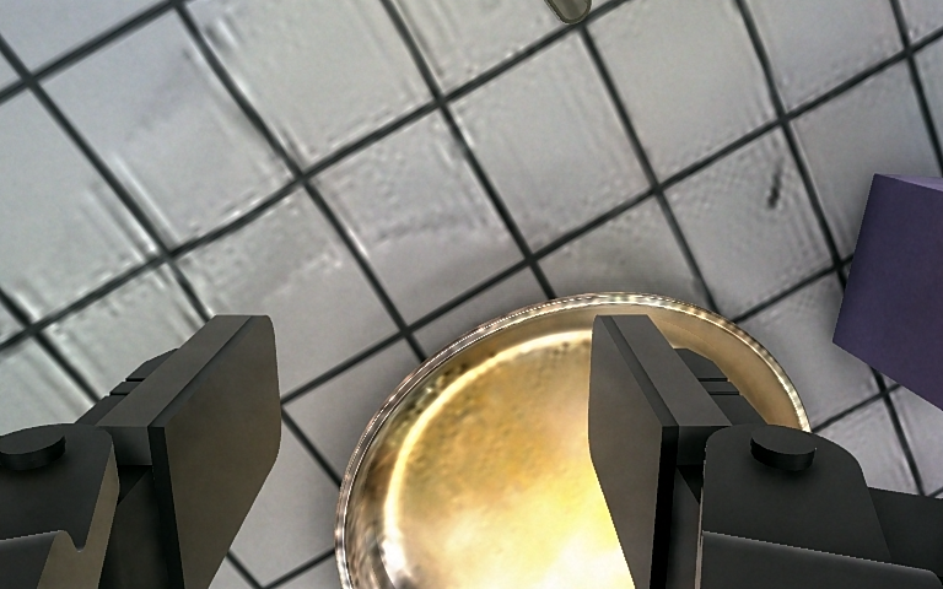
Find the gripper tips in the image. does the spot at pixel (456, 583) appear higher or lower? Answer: lower
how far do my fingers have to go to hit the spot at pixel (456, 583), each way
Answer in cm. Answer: 0.1 cm to the right / 10.7 cm down / 9.8 cm forward
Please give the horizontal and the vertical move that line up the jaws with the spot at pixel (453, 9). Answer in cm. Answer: 0.1 cm to the right / 5.7 cm up
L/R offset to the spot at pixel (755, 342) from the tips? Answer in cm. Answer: 8.2 cm to the right
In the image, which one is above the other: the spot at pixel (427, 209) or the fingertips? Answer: the spot at pixel (427, 209)
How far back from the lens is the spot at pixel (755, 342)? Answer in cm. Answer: 20.3 cm
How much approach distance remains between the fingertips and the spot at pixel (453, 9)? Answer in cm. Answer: 9.3 cm
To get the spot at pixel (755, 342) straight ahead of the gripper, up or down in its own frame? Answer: down
